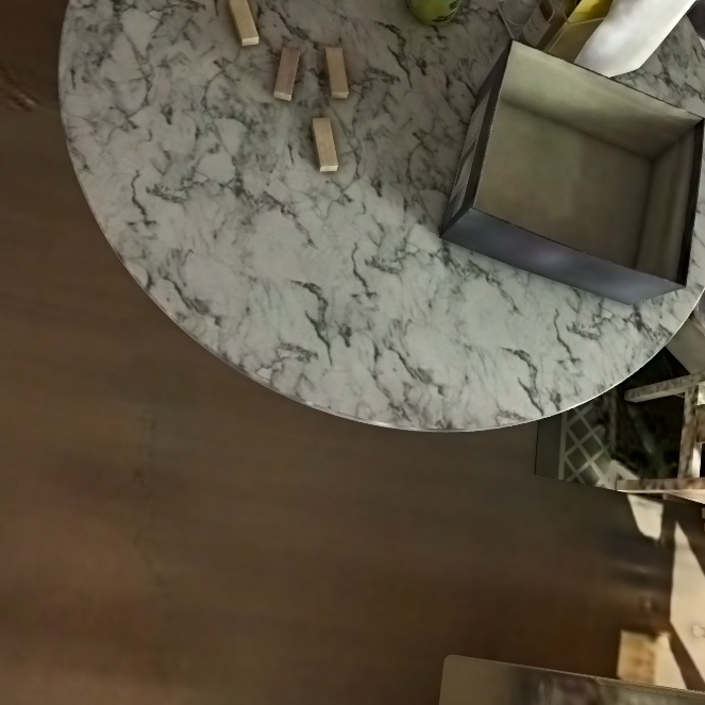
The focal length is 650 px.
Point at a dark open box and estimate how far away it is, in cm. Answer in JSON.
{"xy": [567, 150], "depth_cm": 99.2}
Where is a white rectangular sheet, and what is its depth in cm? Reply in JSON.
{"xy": [630, 26], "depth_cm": 92.3}
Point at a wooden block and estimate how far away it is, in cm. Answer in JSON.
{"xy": [246, 28], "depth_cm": 91.7}
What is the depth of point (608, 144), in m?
1.013
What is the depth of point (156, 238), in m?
0.818
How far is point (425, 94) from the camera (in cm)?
97.0
